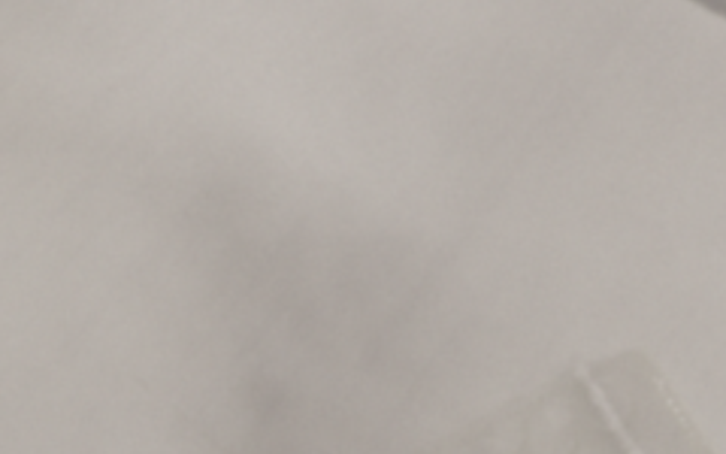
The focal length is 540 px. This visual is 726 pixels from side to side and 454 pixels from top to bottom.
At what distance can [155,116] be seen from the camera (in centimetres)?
20.7

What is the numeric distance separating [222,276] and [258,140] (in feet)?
0.186

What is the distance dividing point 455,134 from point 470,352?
0.086 meters

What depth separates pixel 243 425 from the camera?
0.544 feet

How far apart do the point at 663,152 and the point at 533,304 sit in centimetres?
8.7

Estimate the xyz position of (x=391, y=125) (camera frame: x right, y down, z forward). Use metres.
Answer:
(0.008, -0.038, 0.221)

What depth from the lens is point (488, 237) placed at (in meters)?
0.208

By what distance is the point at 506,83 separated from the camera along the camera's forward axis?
0.238 m

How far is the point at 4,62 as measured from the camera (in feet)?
0.676

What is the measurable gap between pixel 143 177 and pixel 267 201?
0.048 m

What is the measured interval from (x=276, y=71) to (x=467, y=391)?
0.144 metres

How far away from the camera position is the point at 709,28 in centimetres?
26.5

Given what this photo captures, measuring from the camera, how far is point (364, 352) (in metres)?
0.183

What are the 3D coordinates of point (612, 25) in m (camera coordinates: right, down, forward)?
(0.102, -0.083, 0.258)

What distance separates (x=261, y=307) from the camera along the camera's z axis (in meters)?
0.183

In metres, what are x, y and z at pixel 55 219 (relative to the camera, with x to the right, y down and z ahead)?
(-0.113, -0.002, 0.183)

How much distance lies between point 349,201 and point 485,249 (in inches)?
2.08

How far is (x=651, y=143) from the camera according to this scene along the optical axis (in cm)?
23.6
